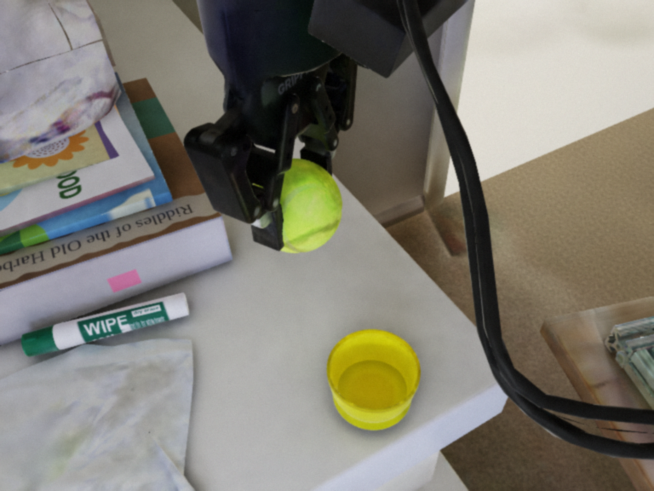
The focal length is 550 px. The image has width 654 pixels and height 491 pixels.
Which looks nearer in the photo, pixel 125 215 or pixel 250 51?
pixel 250 51

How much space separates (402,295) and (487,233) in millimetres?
272

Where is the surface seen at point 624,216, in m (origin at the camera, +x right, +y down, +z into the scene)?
(1.098, -0.108, 2.013)

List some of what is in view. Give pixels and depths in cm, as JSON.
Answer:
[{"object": "blue picture book", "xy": [157, 189], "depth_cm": 42.9}, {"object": "yellow cup", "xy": [369, 382], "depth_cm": 36.9}]

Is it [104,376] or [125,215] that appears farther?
[125,215]

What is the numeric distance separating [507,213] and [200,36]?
5.109ft

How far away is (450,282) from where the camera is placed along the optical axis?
1823 mm

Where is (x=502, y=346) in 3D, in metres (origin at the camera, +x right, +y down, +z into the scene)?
(0.048, 0.028, 0.149)

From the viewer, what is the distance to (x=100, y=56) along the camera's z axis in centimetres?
49.8

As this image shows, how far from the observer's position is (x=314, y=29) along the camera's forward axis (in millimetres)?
207

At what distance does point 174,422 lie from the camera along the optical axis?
1.163 ft

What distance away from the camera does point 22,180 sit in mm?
431

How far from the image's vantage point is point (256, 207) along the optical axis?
0.310 metres

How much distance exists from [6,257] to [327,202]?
0.785 ft

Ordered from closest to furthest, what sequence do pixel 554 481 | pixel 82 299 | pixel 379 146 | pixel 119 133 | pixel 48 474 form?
1. pixel 48 474
2. pixel 82 299
3. pixel 119 133
4. pixel 554 481
5. pixel 379 146

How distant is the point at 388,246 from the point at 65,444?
0.278 meters

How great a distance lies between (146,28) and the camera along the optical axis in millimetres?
773

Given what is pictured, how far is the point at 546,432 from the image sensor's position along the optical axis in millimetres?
1455
